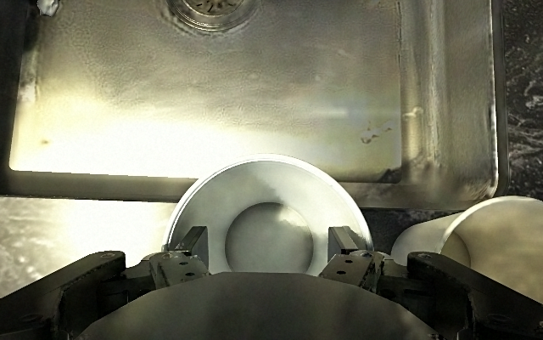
From where this photo was taken, how far away is the spot at pixel (218, 153)?
A. 45.5 centimeters
B. 87.6 centimeters
C. 12.2 centimeters
D. 23.6 centimeters
Answer: A
Find the distance between the spot at pixel (258, 203) and the camera.
A. 26.5 centimeters
B. 69.0 centimeters
C. 111.2 centimeters
D. 42.8 centimeters
Answer: A
What's the distance from my viewpoint to the spot at pixel (450, 251)?
A. 17.1 centimeters
B. 29.1 centimeters
Answer: B
I want the depth gap: how far behind the spot at pixel (475, 312) is the spot at pixel (109, 2)?
A. 67.7 centimeters
B. 38.8 centimeters
Answer: B
Based on this photo, what's the distance between the spot at pixel (475, 312) and the spot at pixel (312, 39)?
A. 23.1 centimeters
B. 12.5 centimeters
C. 42.8 centimeters
Answer: C
Estimate how far from the lens the spot at pixel (312, 39) is.
A. 73.8 centimeters
B. 19.5 centimeters
C. 47.4 centimeters
D. 30.4 centimeters
Answer: C
